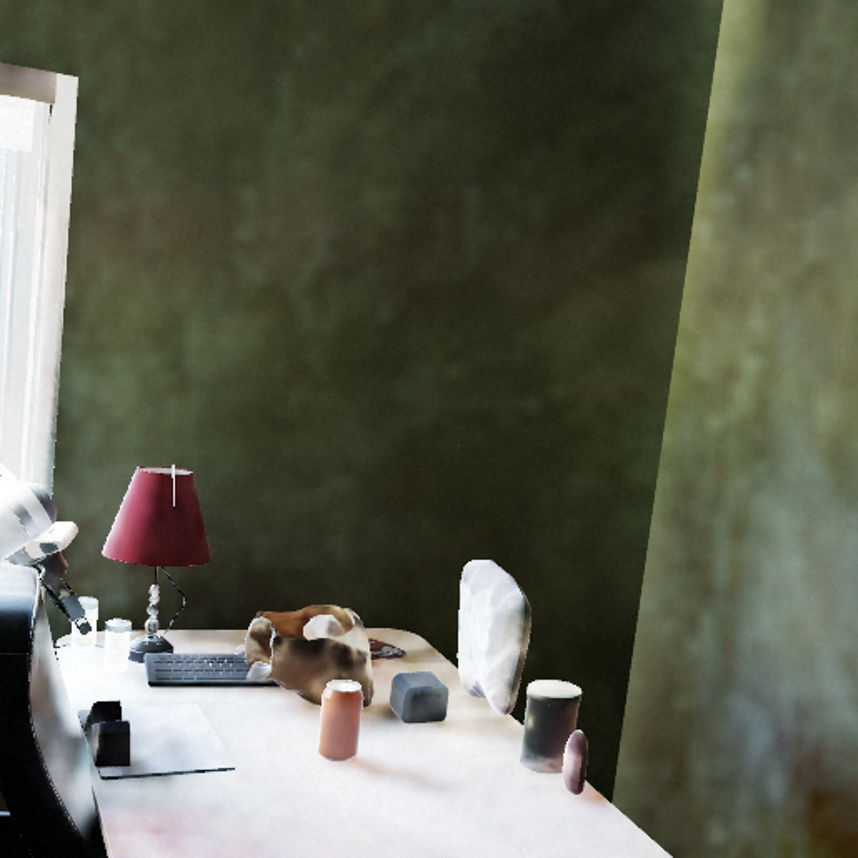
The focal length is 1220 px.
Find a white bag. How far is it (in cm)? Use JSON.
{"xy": [493, 650], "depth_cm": 219.2}
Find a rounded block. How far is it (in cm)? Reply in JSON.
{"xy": [429, 688], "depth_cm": 217.9}
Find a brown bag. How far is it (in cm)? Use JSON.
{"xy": [340, 648], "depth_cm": 221.1}
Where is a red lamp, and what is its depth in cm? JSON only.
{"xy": [152, 498], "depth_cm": 225.5}
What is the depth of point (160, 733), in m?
1.977
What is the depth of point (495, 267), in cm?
275.6
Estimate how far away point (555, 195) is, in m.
2.786
